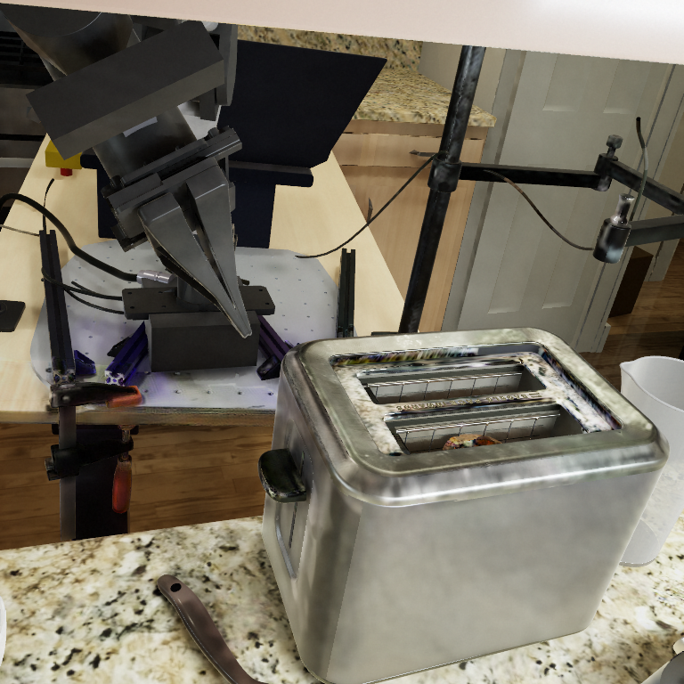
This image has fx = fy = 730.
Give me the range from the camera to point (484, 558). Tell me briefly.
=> Depth: 0.488 m.
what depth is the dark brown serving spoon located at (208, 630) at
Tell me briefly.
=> It's roughly 0.540 m from the lens.
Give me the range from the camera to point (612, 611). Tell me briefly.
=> Close to 0.629 m.
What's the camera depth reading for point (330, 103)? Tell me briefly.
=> 1.230 m or so.
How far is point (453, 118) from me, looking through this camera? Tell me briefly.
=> Close to 0.932 m.
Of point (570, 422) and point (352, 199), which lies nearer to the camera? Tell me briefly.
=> It looks like point (570, 422) is nearer.
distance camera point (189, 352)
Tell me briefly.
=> 0.960 m or so.
